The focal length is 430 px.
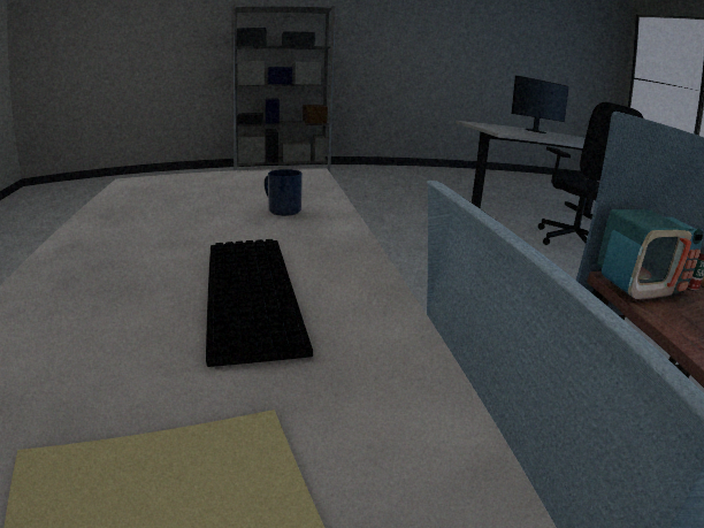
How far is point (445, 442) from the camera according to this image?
1.309 ft

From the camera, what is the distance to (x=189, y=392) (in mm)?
440

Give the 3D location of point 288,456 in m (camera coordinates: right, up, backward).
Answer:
(-0.057, -0.175, -0.365)

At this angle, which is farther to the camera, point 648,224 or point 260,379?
point 648,224

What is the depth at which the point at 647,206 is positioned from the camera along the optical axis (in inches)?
29.23

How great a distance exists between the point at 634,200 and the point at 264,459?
80.0cm

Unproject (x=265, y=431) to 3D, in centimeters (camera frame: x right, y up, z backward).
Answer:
(-8.3, -16.2, -39.0)

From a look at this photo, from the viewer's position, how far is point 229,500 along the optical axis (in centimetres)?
31.2

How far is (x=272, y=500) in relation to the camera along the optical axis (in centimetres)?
31.8

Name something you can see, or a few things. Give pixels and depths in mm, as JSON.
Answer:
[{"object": "keyboard", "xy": [260, 308], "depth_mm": 576}, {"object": "desk mug", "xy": [287, 200], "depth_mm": 975}]

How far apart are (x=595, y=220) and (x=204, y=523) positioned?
778mm

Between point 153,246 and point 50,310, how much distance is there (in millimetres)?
273

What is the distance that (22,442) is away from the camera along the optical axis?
1.084 feet

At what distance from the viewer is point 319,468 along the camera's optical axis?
0.362m

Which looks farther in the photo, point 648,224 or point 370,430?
point 648,224

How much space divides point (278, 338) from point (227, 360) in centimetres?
6.9

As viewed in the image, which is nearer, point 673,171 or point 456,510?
point 456,510

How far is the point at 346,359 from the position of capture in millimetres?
517
